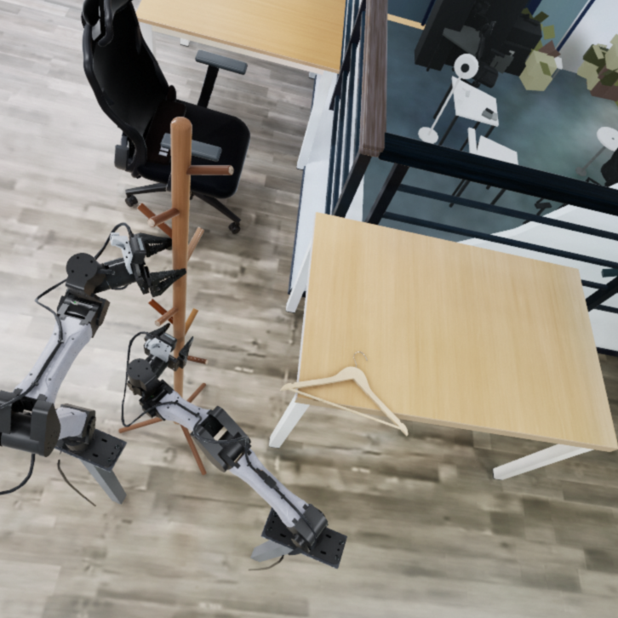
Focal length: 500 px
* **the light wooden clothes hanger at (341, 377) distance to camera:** 5.6 feet
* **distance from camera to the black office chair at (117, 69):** 7.1 feet
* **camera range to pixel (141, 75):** 7.6 feet
